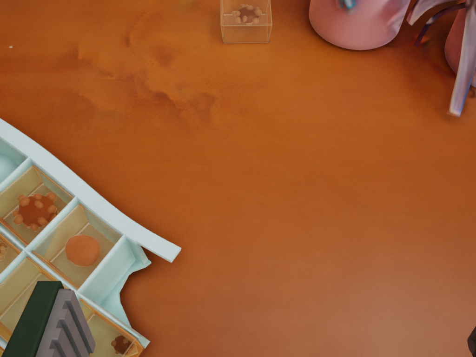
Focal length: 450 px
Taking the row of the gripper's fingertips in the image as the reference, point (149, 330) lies below it.
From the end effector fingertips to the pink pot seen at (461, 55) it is 19 cm.
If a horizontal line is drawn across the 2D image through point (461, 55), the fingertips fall below it.
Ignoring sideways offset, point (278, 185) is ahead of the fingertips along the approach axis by 11 cm.
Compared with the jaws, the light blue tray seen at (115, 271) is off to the left.
